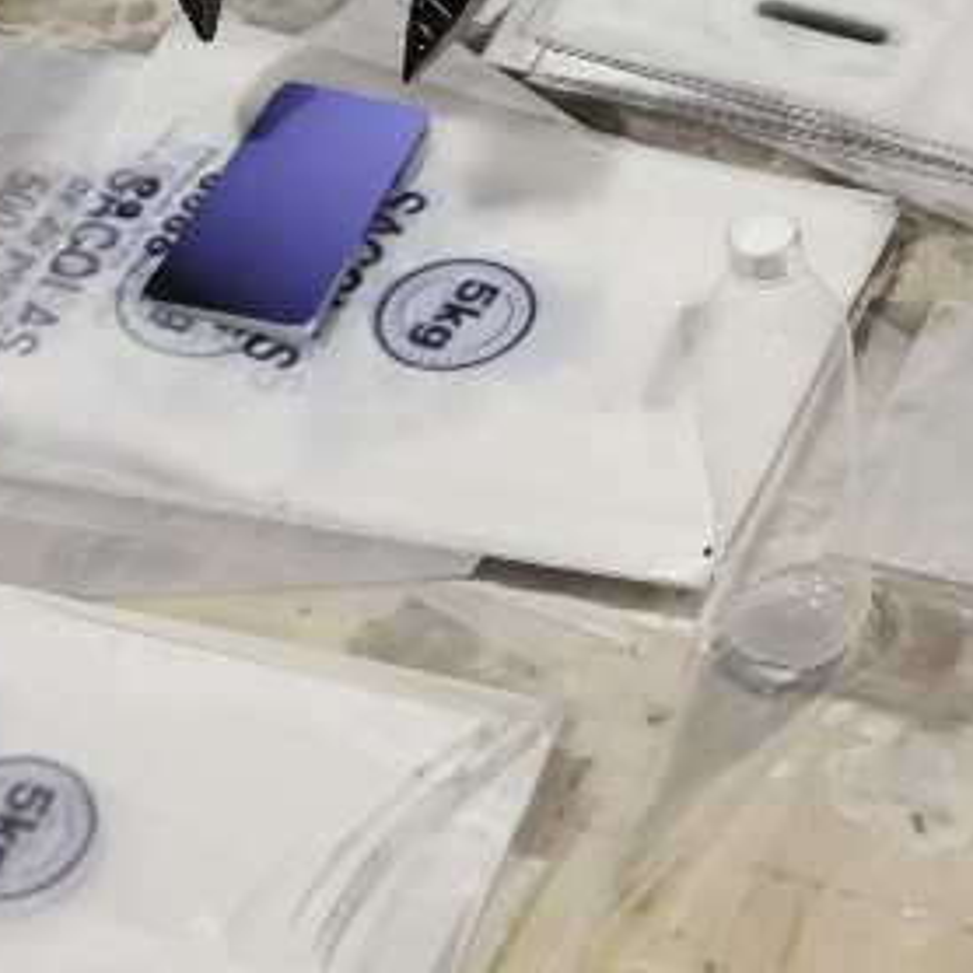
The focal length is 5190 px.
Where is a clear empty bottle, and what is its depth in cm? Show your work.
Pixel: (803, 547)
Opposite edges: (703, 466), (860, 451)
Span in the image = √((860 - 703)² + (466 - 451)²) = 158 px
True span ≈ 6.1 cm
Depth = focal length × true span / span in the image = 5190 × 6.1 / 158 = 200.4 cm
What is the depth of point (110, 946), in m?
1.933
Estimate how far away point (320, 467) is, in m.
2.159
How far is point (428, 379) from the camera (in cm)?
219.4
